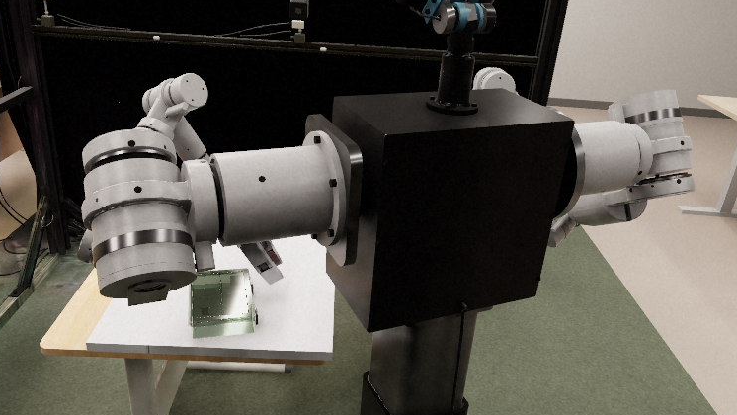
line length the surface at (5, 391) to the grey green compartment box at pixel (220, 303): 1.21m.
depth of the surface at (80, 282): 2.62m.
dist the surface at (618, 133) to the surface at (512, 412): 1.44m.
